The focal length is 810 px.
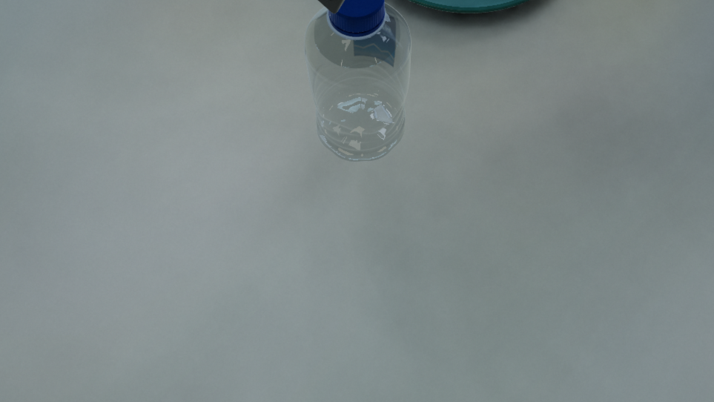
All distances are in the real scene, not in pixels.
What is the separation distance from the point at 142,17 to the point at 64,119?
3.75 inches

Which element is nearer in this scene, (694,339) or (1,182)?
(694,339)

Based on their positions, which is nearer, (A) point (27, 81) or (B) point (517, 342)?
(B) point (517, 342)

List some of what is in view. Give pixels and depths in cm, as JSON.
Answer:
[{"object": "clear bottle", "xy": [348, 117], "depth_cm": 47.4}]

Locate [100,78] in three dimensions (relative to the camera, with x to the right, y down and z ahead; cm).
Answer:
(-17.8, -8.5, 56.4)

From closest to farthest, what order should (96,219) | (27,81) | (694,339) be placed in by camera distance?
(694,339) → (96,219) → (27,81)

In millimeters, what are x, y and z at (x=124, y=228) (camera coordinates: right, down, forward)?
(-147, 18, 515)

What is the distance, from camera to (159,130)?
545mm

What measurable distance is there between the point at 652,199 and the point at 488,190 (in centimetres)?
10.4

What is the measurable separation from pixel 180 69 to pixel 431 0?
0.181 meters

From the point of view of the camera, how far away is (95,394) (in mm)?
471

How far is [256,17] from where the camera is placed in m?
0.582

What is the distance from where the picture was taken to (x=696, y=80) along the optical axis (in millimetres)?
551

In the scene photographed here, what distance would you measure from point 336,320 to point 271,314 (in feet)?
0.130

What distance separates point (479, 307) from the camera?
0.487 meters

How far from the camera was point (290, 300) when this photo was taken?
49.2 cm

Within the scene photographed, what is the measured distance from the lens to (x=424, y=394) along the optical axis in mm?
466

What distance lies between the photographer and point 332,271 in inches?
19.64
